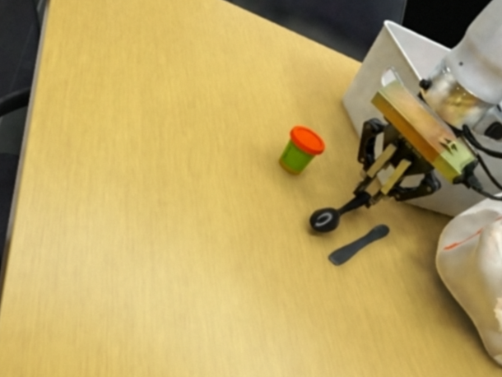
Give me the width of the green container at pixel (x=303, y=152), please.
~4cm
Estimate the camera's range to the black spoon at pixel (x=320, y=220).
~85cm
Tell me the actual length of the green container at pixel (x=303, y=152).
~7cm
